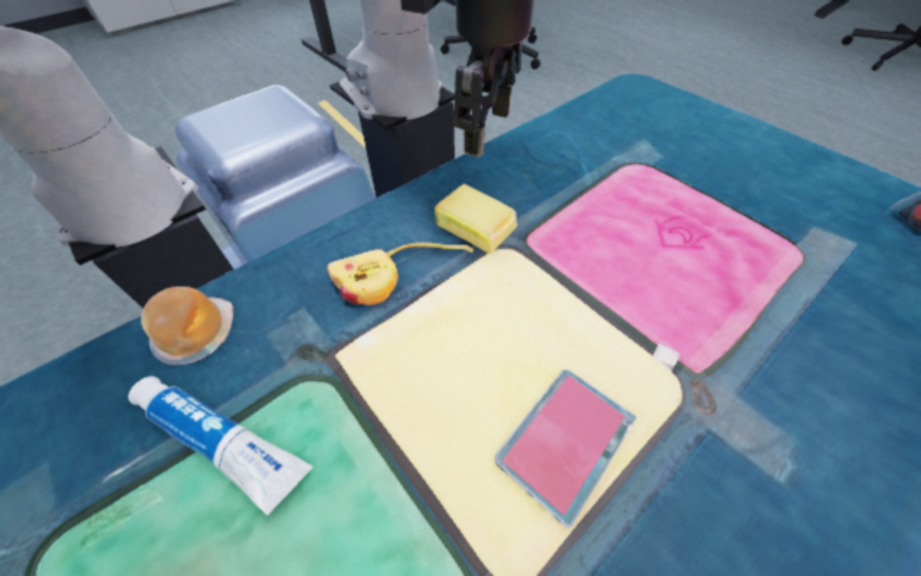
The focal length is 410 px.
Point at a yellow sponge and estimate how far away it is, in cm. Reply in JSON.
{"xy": [468, 206], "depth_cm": 56.7}
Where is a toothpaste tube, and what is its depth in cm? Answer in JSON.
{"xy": [226, 451], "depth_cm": 36.4}
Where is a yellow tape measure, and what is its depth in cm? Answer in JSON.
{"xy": [371, 288], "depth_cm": 48.9}
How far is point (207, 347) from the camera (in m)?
0.468
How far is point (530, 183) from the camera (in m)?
0.652
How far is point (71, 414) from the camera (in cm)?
42.4
